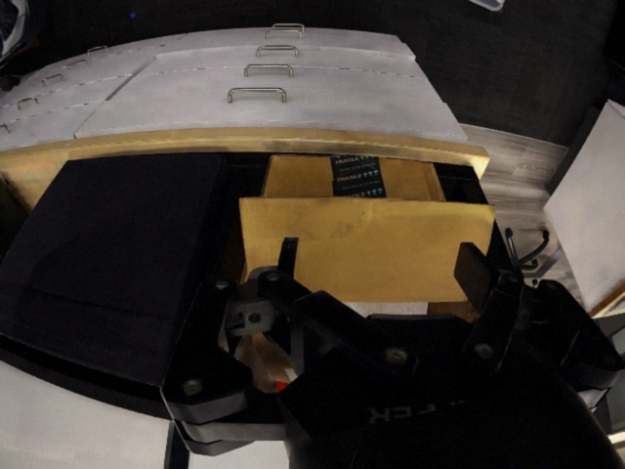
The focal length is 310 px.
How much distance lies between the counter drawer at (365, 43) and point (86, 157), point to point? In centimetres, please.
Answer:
79
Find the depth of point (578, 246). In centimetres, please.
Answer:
125
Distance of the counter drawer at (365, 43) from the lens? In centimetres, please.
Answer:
80
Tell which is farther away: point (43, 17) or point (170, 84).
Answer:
point (43, 17)
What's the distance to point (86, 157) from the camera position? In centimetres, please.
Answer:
49
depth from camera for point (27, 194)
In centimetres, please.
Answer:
57
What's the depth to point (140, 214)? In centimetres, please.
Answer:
36
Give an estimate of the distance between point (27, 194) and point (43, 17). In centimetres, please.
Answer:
102
